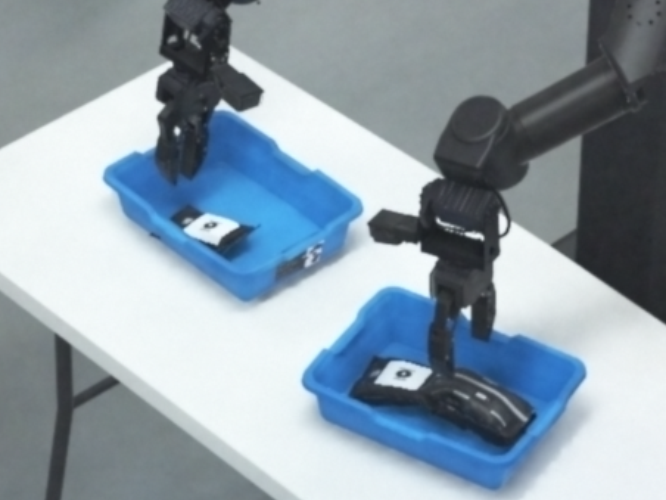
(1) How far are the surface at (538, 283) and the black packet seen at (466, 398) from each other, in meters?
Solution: 0.34 meters
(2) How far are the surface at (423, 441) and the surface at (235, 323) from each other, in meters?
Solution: 0.41 meters
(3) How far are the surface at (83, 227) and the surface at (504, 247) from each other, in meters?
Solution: 0.60 meters
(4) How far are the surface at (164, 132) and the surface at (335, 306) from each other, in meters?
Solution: 0.34 meters
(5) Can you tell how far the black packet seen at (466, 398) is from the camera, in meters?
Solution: 4.35 meters
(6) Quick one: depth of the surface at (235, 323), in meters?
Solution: 4.57 meters
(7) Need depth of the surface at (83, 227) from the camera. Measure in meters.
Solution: 4.73 meters
